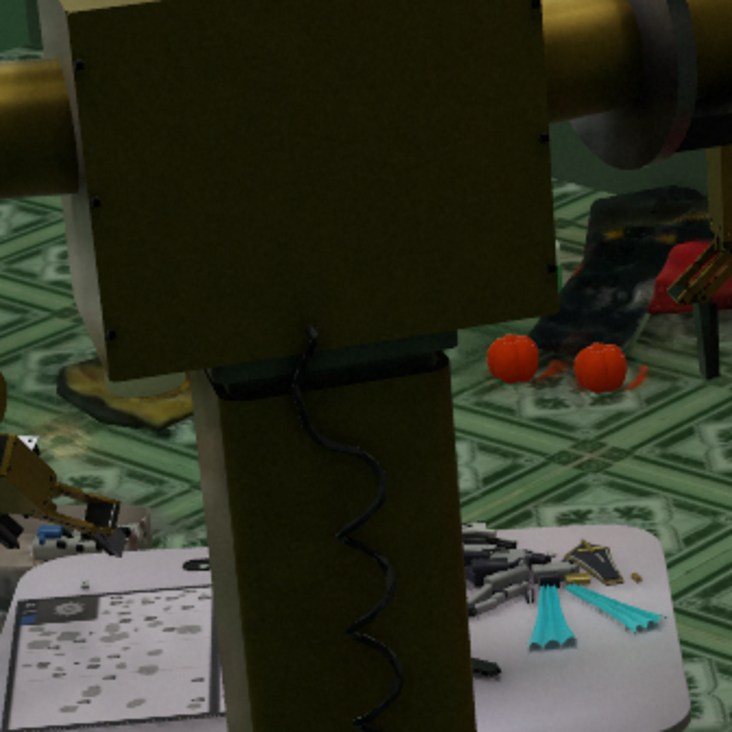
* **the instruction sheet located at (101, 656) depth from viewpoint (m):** 2.89
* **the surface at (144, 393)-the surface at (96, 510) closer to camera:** surface at (96, 510)
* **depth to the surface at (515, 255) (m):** 2.16
